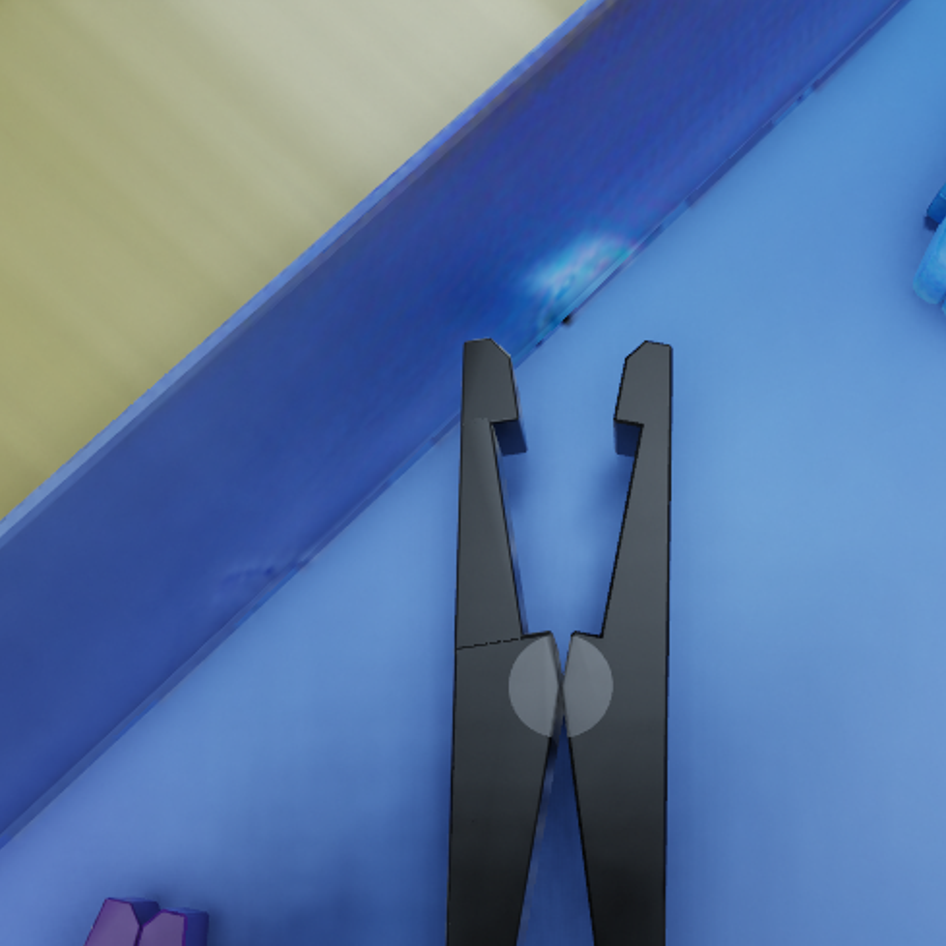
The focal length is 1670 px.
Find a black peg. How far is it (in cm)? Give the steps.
Pixel: (502, 863)
Endpoints: (450, 750), (666, 754)
Apparent span = sqrt((666 - 450)^2 + (754 - 750)^2) = 216 px
True span ≈ 1.9 cm
Depth = focal length * true span / apparent span = 1670 * 1.9 / 216 = 14.7 cm
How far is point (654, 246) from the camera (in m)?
0.19
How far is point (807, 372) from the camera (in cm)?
18.8
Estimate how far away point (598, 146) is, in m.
0.17
